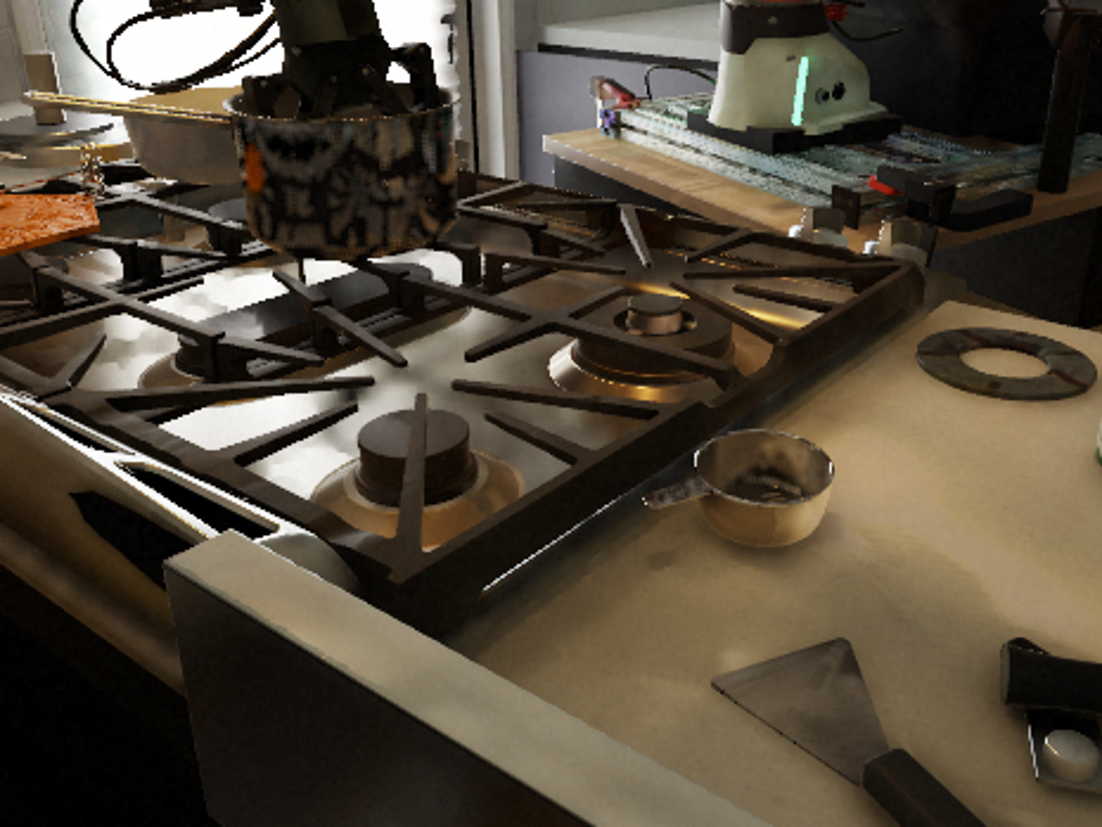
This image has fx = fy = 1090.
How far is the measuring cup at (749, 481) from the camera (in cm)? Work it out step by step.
Physical span ~ 6.8 cm
Edge pixels: (694, 459), (824, 511)
Span in pixels = sqrt((824 - 694)**2 + (511 - 459)**2) = 140 px
Distance from the camera = focal length * physical span / span in pixels = 1090 * 6.8 / 140 = 52.9 cm
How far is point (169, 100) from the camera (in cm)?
107.3
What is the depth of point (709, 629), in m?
0.465
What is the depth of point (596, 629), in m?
0.465
